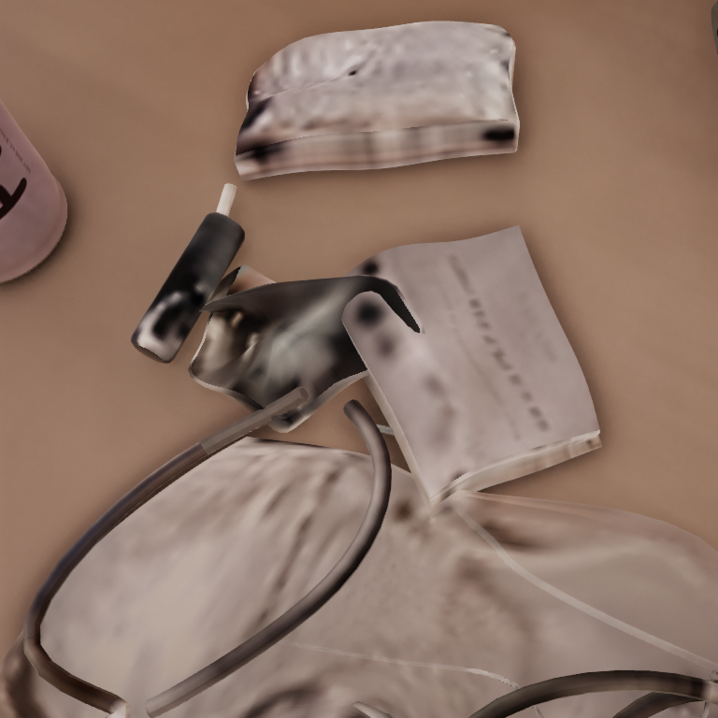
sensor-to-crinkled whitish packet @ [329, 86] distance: 40.5 centimetres.
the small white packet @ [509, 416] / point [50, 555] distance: 18.6 centimetres.
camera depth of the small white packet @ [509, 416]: 35.1 centimetres.
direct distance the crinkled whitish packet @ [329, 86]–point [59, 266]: 14.3 centimetres.
